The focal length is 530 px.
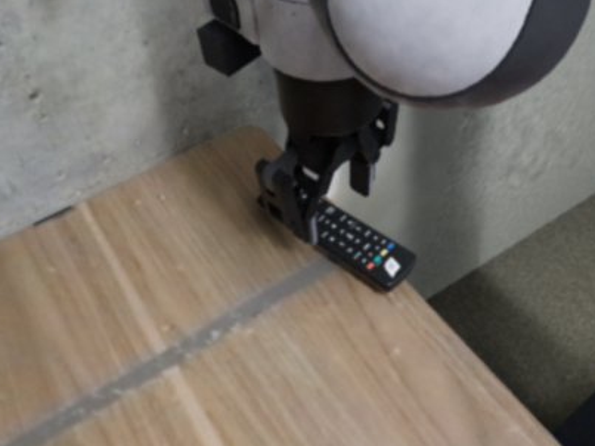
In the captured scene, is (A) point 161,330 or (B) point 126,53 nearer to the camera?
(A) point 161,330

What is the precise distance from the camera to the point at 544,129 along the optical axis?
112.9 centimetres

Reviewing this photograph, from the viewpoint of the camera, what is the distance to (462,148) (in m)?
0.992

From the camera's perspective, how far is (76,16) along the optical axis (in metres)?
0.478

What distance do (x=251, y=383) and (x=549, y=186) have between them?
1199 mm

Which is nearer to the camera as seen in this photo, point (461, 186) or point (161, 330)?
point (161, 330)

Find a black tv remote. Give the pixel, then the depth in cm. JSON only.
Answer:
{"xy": [341, 241], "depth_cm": 48.0}

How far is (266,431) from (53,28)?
1.243ft

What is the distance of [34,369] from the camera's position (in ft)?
1.458

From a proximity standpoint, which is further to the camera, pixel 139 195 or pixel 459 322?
pixel 459 322

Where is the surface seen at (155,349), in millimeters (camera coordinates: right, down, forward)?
(-123, 111, 448)

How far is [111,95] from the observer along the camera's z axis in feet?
1.771

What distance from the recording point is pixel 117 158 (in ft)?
1.931

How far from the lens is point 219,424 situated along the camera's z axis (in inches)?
15.73

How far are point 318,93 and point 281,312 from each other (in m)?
0.203

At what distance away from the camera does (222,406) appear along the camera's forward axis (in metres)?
0.409

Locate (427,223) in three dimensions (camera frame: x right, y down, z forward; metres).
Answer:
(0.275, 0.008, 1.118)

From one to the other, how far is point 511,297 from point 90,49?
1252 mm
